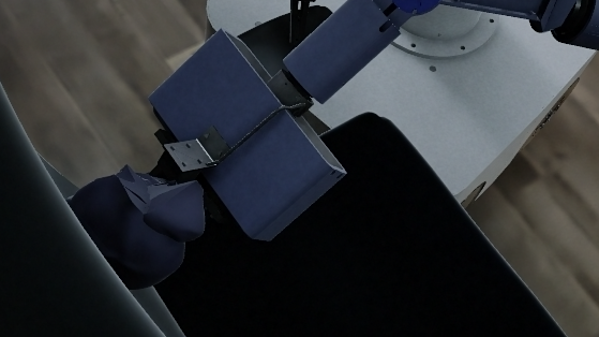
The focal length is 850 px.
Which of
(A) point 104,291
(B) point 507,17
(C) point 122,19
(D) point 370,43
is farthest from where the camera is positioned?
(C) point 122,19

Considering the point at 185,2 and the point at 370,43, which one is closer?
the point at 370,43

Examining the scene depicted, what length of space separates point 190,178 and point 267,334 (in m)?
0.417

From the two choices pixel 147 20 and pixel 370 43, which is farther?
pixel 147 20

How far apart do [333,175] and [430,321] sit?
0.469 metres

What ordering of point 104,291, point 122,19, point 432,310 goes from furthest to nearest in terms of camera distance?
point 122,19 > point 432,310 > point 104,291

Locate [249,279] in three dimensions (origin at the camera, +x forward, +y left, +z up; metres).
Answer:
(1.040, 0.062, -0.136)

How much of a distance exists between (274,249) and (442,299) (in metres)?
0.221

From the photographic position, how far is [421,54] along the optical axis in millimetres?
1425

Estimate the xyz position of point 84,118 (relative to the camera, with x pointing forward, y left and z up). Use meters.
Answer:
(1.663, 0.418, 0.097)

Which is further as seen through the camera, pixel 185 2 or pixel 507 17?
pixel 185 2

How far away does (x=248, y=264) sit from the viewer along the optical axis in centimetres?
104.7

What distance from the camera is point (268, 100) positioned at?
2.118ft

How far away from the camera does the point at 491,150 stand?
1.360m

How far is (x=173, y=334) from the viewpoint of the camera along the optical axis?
0.750 m

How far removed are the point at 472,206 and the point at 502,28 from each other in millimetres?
376

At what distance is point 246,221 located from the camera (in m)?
0.638

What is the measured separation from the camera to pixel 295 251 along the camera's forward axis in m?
1.063

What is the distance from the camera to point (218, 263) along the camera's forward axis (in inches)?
41.00

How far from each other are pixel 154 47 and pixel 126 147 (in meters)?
0.243

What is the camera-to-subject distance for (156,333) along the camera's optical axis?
0.935ft

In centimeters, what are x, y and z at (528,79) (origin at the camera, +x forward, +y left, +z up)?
(144.0, -39.2, 15.1)

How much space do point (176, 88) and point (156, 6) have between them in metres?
1.192
